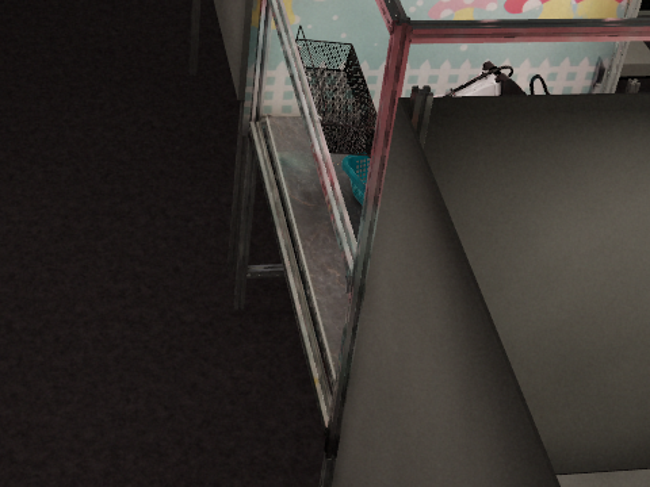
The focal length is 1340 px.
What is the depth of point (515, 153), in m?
2.339
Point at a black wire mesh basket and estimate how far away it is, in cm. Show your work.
Location: (352, 75)
Edges: (313, 98), (365, 81)
Span in pixels = √((365 − 313)² + (98 − 81)²) = 55 px
Real span ≈ 13.6 cm
Depth = focal length × real span / span in pixels = 1340 × 13.6 / 55 = 331.3 cm
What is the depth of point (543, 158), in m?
2.356
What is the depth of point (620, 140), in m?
2.354
